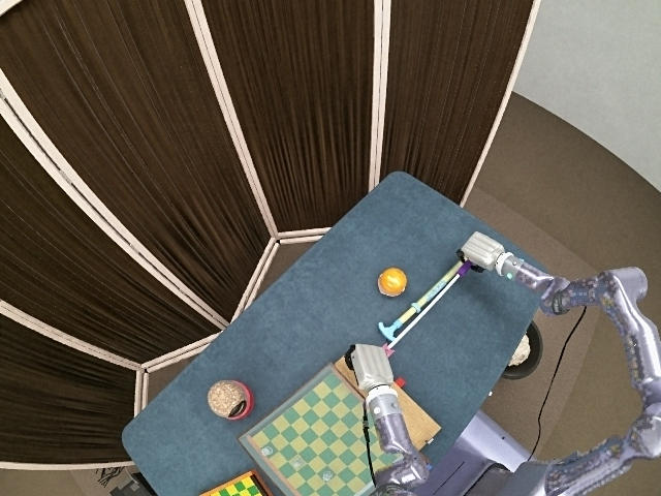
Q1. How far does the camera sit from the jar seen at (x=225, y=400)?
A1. 0.679 m.

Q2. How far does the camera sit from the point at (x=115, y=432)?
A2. 1.084 m.

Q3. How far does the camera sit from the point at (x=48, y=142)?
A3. 0.435 m.

